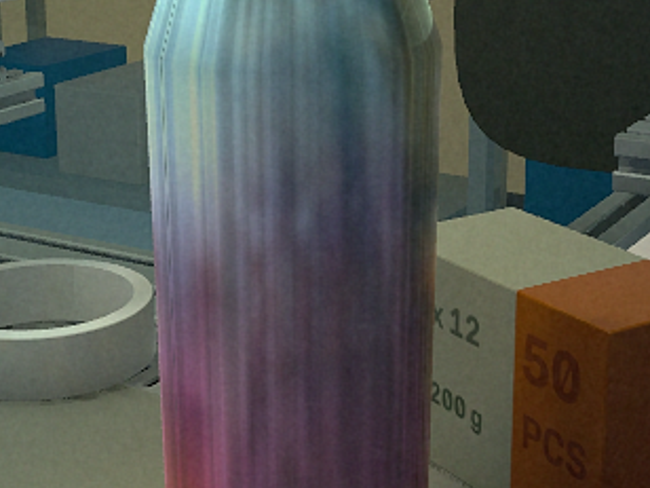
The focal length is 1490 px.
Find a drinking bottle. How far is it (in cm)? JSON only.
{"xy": [290, 484], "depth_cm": 36.7}
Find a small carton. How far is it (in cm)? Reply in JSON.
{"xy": [640, 410], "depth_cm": 41.1}
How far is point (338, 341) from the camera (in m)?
0.359
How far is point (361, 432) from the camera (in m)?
0.368
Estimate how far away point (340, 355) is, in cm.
36.0
